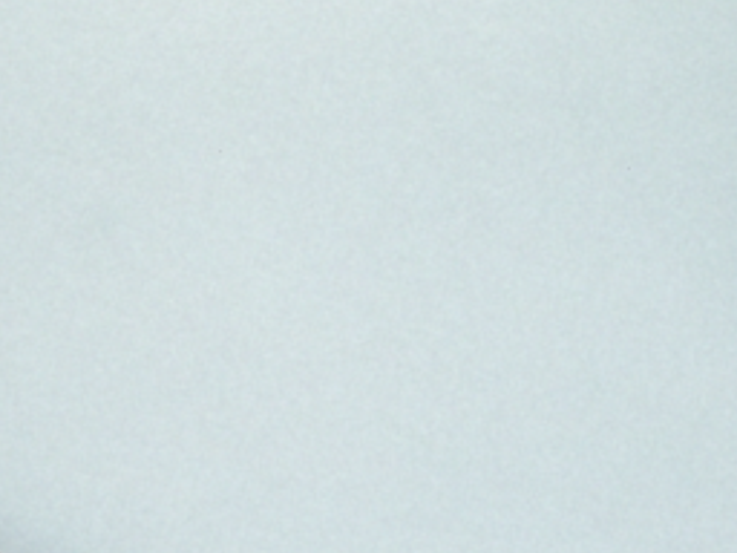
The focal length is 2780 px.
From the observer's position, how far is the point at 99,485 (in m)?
0.345

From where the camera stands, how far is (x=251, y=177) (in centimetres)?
40.1

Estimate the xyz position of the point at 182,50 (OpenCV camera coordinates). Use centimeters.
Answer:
(-2.9, -3.5, 42.7)

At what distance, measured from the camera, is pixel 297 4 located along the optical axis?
1.448ft

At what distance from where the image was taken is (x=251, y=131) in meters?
0.411

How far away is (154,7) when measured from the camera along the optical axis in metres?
0.436

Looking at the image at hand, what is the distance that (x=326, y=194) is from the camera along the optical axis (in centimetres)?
40.0

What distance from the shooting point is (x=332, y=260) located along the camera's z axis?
38.7 cm

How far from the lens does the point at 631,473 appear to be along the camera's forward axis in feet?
1.170

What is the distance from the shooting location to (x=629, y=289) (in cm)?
38.9

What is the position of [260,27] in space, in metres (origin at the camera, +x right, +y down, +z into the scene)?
(-0.017, -0.039, 0.435)
